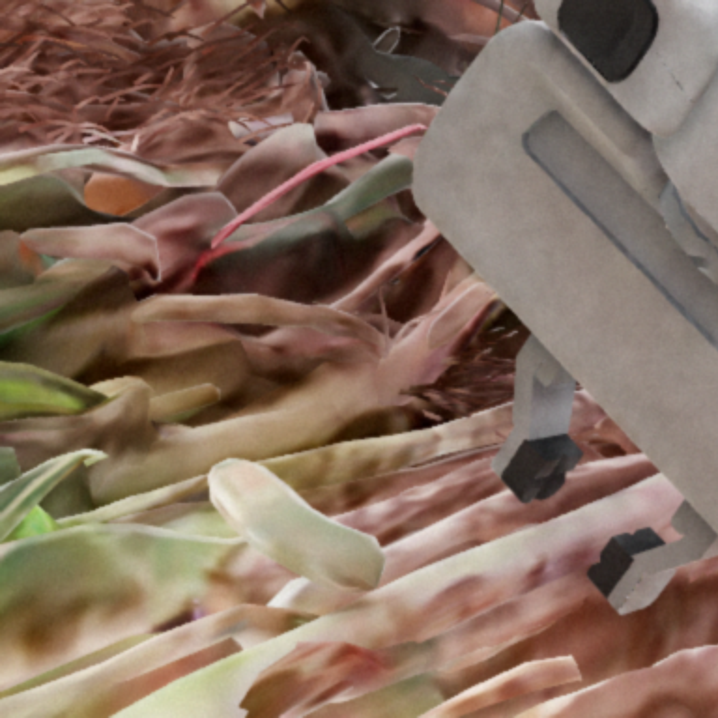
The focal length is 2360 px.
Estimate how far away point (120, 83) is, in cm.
81.5
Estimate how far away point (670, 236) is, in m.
0.616
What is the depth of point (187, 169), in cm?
77.2
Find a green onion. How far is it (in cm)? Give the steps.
Location: (386, 459)
Edge pixels: (384, 437), (392, 472)
Size in the image = √((392 − 384)² + (472 − 437)²) = 36 px
Real size ≈ 1.1 cm
Depth = focal length × real size / size in the image = 2360 × 1.1 / 36 = 72.1 cm
